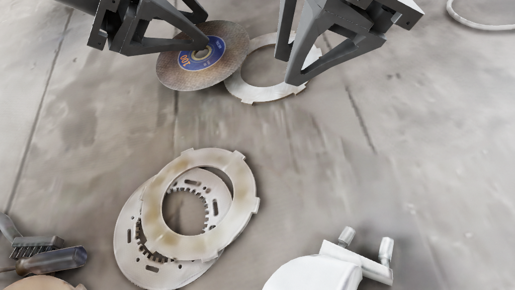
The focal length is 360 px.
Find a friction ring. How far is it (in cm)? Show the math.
Pixel: (190, 247)
Edge pixels: (150, 252), (245, 157)
Size in pixels = √((245 - 150)² + (252 - 157)²) = 134 px
Physical size ≈ 10.2 cm
Depth = focal length × physical size / size in pixels = 360 × 10.2 / 134 = 27.4 cm
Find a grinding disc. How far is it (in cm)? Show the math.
Pixel: (212, 71)
Edge pixels: (166, 86), (241, 26)
Size in pixels = √((241 - 166)² + (86 - 26)²) = 96 px
Physical size ≈ 9.8 cm
Depth = focal length × physical size / size in pixels = 360 × 9.8 / 96 = 36.8 cm
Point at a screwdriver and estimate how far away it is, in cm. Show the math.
Pixel: (42, 266)
Edge pixels: (41, 252), (45, 273)
Size in pixels = √((45 - 41)² + (273 - 252)²) = 21 px
Physical size ≈ 1.6 cm
Depth = focal length × physical size / size in pixels = 360 × 1.6 / 21 = 27.4 cm
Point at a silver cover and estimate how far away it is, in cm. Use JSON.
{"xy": [335, 269], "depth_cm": 18.1}
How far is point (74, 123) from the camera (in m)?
0.381
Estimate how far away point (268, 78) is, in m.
0.344
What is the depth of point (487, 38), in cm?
30.4
